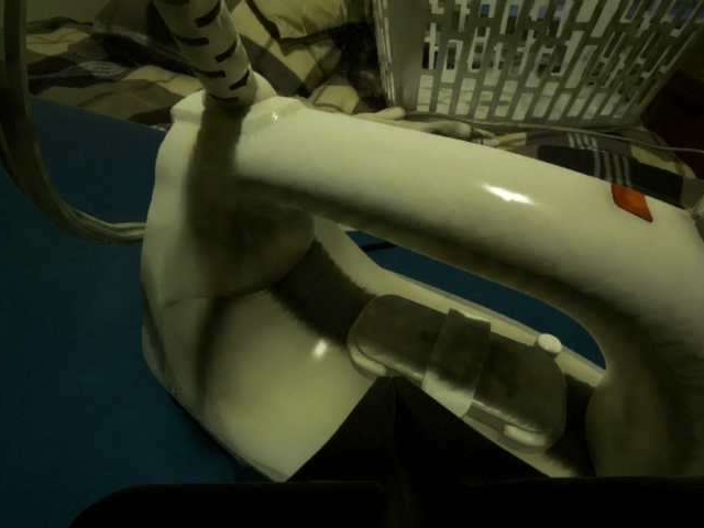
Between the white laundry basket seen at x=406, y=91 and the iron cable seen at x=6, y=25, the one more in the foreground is the iron cable.
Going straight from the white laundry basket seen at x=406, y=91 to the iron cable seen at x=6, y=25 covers 21.8 inches.
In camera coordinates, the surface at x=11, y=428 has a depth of 5.8 inches.
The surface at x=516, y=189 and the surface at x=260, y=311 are 3.5 inches apart.
